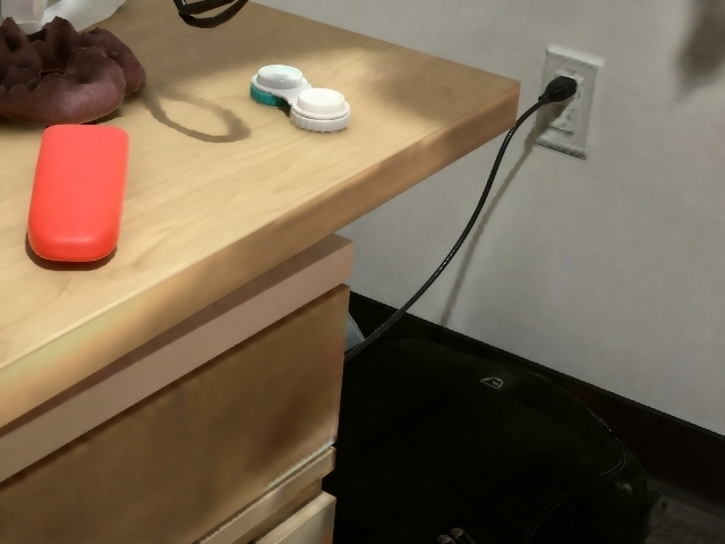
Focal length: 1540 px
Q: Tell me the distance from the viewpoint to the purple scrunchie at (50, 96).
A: around 2.5 ft
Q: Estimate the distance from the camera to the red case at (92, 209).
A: around 2.2 ft
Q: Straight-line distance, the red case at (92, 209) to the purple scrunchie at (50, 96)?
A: around 0.4 ft
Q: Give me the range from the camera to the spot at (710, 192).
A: around 5.6 ft
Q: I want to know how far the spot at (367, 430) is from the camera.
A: around 4.9 ft
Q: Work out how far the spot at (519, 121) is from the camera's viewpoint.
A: around 5.5 ft
